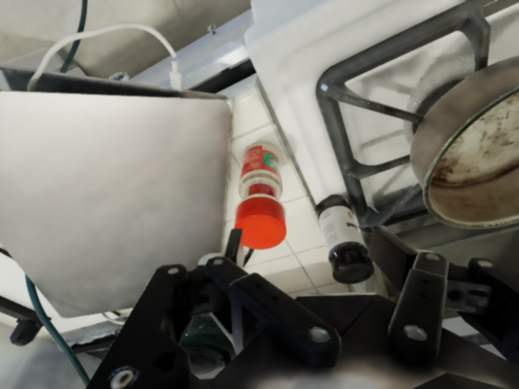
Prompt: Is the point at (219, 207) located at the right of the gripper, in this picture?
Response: no

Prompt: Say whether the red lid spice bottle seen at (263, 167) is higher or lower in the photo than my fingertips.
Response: higher

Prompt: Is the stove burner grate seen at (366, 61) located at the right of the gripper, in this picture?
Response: yes

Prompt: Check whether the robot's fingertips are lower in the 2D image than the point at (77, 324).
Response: no

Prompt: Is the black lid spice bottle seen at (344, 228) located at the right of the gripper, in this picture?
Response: yes

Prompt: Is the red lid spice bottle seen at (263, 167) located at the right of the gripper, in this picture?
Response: no

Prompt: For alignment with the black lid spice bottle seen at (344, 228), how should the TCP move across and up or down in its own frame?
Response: right 0.069 m, then down 0.048 m

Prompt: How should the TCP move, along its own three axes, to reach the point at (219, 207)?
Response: left 0.081 m, then down 0.034 m, then forward 0.151 m

